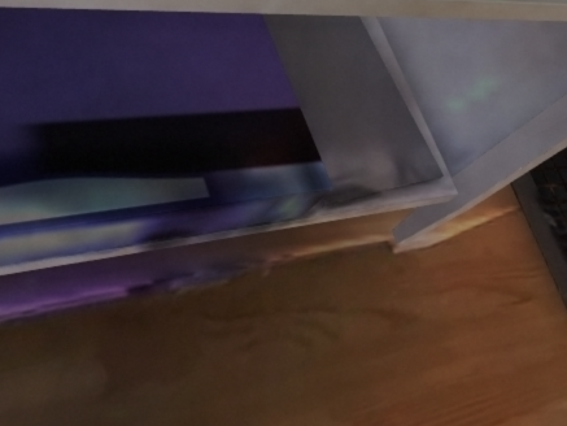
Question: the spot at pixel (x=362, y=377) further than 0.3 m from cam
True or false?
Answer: True

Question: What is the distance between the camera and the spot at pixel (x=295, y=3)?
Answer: Around 0.309 m.

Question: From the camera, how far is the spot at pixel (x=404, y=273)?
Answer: Depth: 0.760 m.

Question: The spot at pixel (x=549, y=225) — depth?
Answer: Approximately 0.900 m.

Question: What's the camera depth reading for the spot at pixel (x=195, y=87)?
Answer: Close to 0.506 m.

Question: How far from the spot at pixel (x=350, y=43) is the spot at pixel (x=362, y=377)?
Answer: Roughly 0.321 m.

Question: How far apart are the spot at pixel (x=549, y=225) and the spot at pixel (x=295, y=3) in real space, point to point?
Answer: About 0.686 m.

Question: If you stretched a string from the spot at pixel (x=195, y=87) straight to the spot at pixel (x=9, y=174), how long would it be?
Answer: About 0.152 m.

